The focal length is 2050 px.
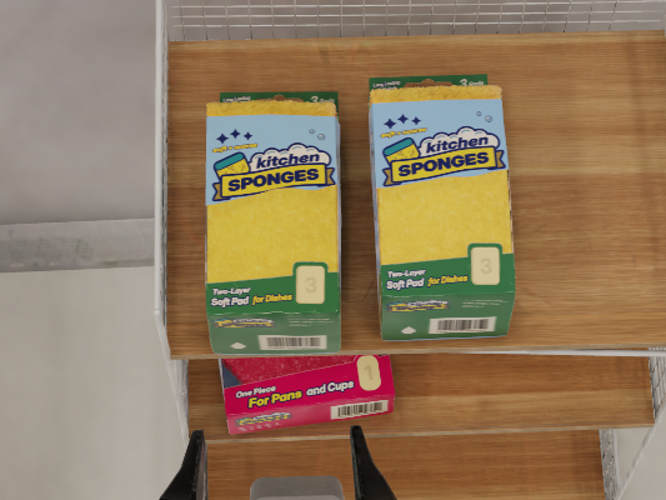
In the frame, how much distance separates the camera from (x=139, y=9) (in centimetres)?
129.4

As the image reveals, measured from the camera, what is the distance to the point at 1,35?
4.322 feet

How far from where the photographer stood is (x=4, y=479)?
1.512m

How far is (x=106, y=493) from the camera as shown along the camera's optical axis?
1508mm

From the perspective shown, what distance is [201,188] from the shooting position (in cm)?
114.9

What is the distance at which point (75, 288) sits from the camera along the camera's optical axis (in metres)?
1.568

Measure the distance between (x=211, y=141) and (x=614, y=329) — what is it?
9.51 inches

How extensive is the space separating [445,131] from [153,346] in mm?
519

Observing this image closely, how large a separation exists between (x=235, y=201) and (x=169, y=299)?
8.1cm

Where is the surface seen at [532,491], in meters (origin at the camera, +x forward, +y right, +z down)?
(1.490, 0.146, 0.176)

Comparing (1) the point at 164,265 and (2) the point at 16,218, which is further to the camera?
(2) the point at 16,218

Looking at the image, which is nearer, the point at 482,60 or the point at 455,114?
the point at 455,114

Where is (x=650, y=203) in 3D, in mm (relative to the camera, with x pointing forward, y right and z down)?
(1145, 178, -26)

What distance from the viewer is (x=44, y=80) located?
4.525 feet

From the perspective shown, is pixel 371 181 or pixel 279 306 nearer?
pixel 279 306

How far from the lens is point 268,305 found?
1053 millimetres

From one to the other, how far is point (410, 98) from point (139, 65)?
0.319 metres
